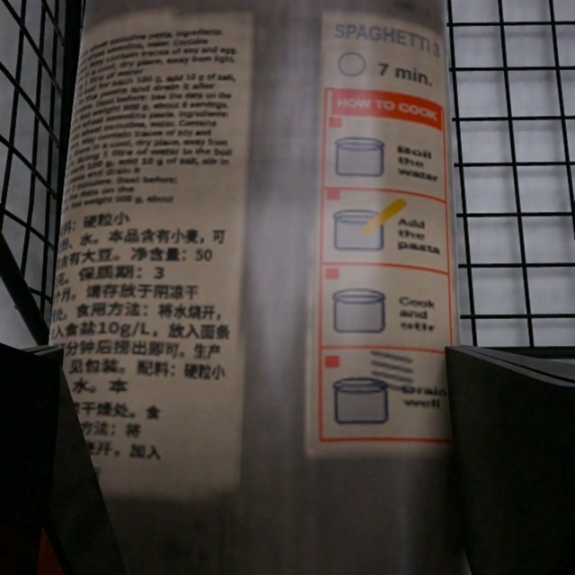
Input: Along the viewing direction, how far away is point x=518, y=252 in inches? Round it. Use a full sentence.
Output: Seen from the camera, point x=518, y=252 lies at a depth of 6 inches.
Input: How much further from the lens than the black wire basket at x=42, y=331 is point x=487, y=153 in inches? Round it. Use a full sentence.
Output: The distance from the camera to point x=487, y=153 exceeds that to the black wire basket at x=42, y=331 by 1 inch.
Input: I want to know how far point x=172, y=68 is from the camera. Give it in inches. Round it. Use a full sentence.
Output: In this image, the depth of point x=172, y=68 is roughly 5 inches.
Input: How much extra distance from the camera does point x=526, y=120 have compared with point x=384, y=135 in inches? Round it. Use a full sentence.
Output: The depth of point x=526, y=120 exceeds that of point x=384, y=135 by 2 inches.
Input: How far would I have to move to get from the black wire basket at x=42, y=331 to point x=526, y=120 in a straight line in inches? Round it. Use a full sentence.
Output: A string stretched from the black wire basket at x=42, y=331 to point x=526, y=120 would measure 5 inches.
